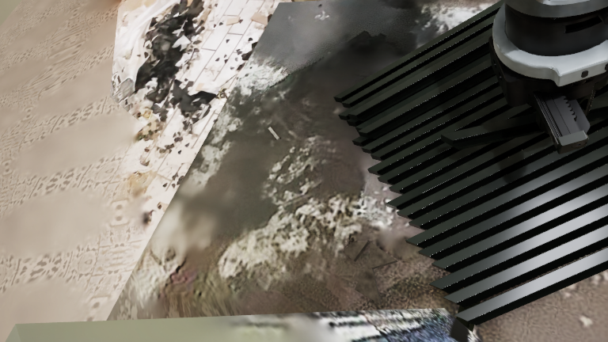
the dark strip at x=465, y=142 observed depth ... 275 mm
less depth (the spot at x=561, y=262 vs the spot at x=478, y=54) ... the spot at x=561, y=262
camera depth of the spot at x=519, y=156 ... 297 mm
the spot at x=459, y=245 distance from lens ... 292 mm
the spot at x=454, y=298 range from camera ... 272 mm
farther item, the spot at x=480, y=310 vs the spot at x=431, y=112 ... the spot at x=431, y=112
